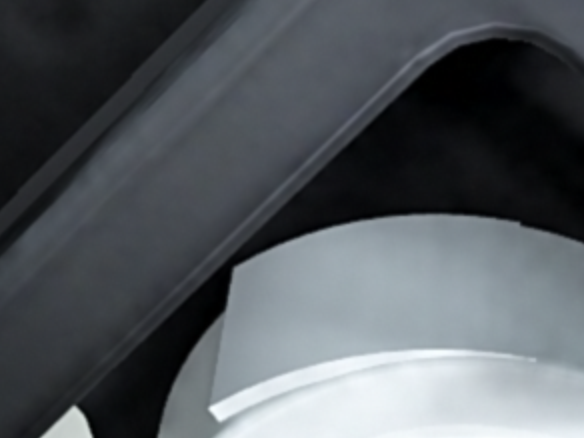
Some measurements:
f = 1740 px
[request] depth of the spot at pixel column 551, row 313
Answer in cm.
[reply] I'd say 11.7 centimetres.
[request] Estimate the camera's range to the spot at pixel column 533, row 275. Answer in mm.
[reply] The depth is 121 millimetres.
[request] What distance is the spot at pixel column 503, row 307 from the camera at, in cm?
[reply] Estimated at 11.6 centimetres.
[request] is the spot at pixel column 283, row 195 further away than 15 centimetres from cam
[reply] No.
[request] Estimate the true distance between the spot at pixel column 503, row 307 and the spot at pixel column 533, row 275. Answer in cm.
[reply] Just about 0.6 centimetres.
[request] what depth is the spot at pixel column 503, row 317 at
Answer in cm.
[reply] Somewhere near 11.5 centimetres.
